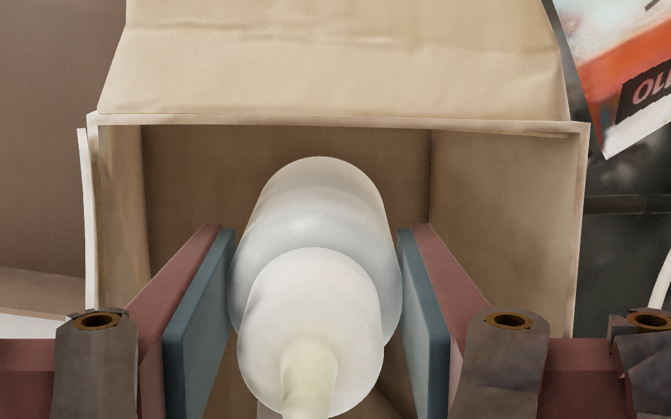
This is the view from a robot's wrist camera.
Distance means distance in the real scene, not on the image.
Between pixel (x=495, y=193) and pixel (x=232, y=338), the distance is 11.8 cm.
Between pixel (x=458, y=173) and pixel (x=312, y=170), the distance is 5.7 cm.
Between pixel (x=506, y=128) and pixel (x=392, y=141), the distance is 10.4 cm.
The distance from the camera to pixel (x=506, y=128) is 14.8 cm.
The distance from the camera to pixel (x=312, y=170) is 18.7 cm.
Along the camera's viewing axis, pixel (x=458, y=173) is 22.5 cm out.
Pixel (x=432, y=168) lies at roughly 25.1 cm from the camera.
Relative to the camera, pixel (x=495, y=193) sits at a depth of 19.5 cm.
